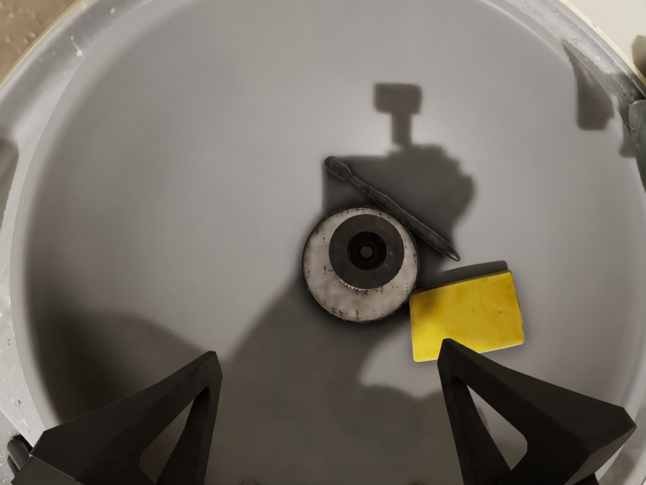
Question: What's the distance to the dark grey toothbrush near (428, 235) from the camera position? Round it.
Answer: about 32 centimeters

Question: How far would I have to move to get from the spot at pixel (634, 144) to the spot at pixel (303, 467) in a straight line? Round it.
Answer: about 41 centimeters

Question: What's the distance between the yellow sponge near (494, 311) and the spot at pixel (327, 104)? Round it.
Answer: about 28 centimeters

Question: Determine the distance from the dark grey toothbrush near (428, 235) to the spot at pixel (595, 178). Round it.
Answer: about 19 centimeters

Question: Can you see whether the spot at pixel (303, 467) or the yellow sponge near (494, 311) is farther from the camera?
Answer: the yellow sponge near (494, 311)

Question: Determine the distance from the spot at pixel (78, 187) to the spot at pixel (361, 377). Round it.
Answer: about 32 centimeters

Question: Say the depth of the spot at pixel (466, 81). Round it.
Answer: about 26 centimeters

